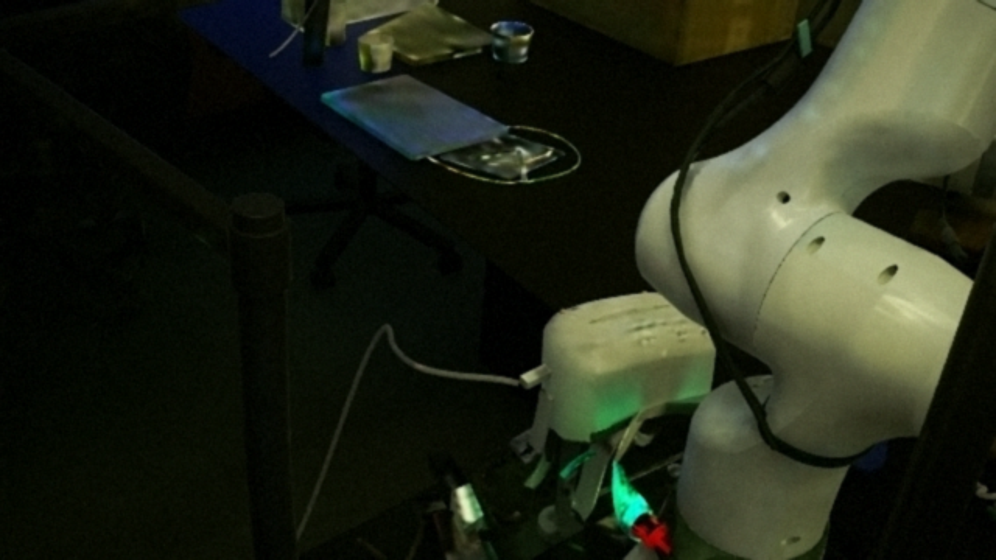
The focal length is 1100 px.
**Can I get the width of the small round container at (517, 42) (feet)? Number only.**
0.3

**Calculate the distance from the cup at (380, 49) to the chair at (369, 203). I need it in feet. Number only.**
2.9

